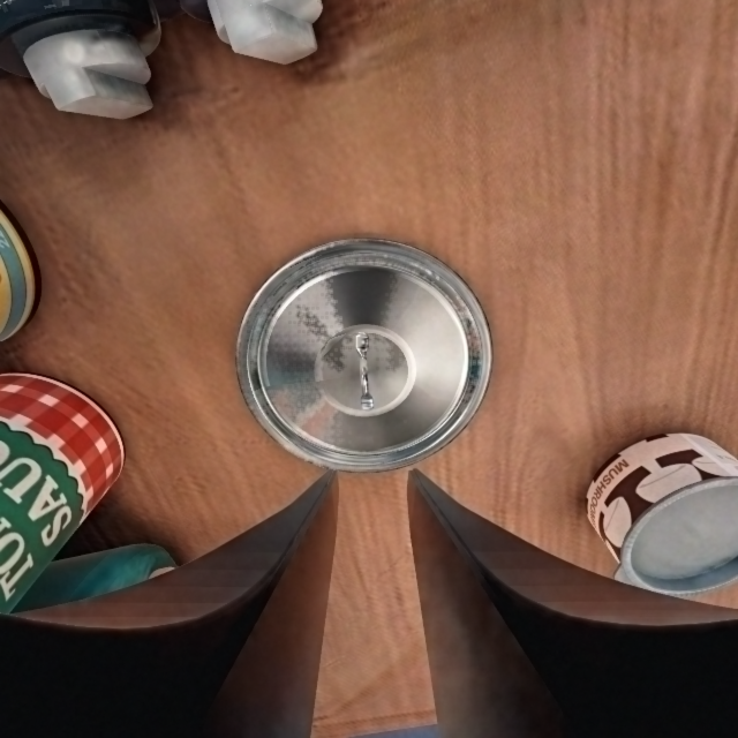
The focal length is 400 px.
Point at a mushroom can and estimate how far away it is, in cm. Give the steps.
Position in the image: (639, 483)
Edges: (593, 525), (710, 439)
Size in the image = sqrt((710 - 593)^2 + (525 - 439)^2) = 145 px
Physical size: about 6.1 cm
Depth = focal length * physical size / size in the image = 400 * 6.1 / 145 = 16.8 cm
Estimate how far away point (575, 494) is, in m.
0.193
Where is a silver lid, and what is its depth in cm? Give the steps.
Position in the image: (397, 384)
Edges: (235, 355), (493, 355)
Size in the image = 493 - 235 = 258 px
Physical size: about 9.9 cm
Depth = focal length * physical size / size in the image = 400 * 9.9 / 258 = 15.3 cm
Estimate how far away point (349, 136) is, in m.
0.127
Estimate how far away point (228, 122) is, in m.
0.125
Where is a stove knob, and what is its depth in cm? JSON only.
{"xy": [82, 60], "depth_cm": 9.4}
